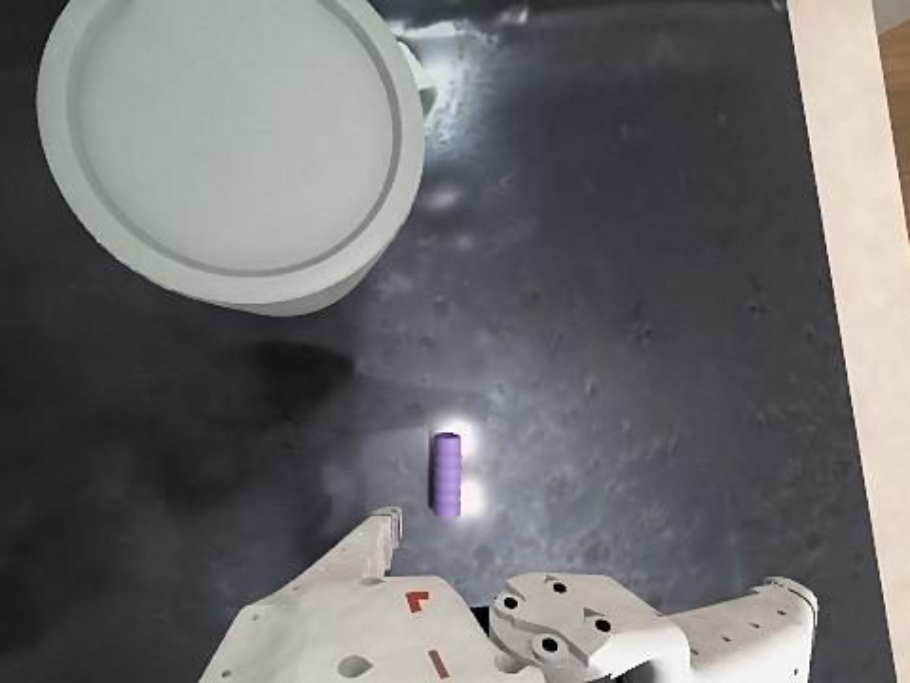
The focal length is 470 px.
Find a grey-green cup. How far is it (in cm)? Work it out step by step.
Location: (182, 148)
Opposite edges: (45, 158), (424, 158)
Size in the image = 424 - 45 = 379 px
Actual size ≈ 8.5 cm
Depth = focal length · actual size / size in the image = 470 · 8.5 / 379 = 10.5 cm
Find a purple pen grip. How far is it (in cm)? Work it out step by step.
Location: (450, 482)
Opposite edges: (448, 432), (448, 519)
Size in the image = 519 - 432 = 87 px
Actual size ≈ 3.8 cm
Depth = focal length · actual size / size in the image = 470 · 3.8 / 87 = 20.5 cm
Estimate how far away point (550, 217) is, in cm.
23.2
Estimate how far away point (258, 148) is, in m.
0.11
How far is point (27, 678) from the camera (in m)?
0.19
